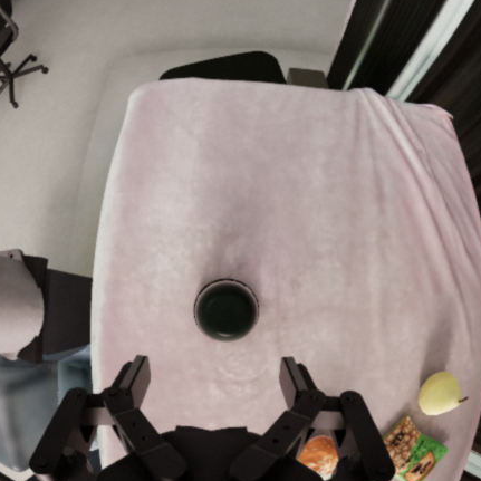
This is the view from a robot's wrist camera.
[INFO] the yellow pear from fingertips, gripper axes: 0.326 m right, 0.159 m down, 0.058 m forward
[INFO] the snack bag at pixel [401, 440] lateral offset from jaws: 0.287 m right
[INFO] tool tip to the spot at pixel [265, 153] along axis: 0.250 m
[INFO] the spot at pixel [355, 388] left/right from fingers: 0.197 m right
[INFO] forward distance from the fingertips along the gripper's axis to the snack bag at pixel [401, 440]: 0.061 m
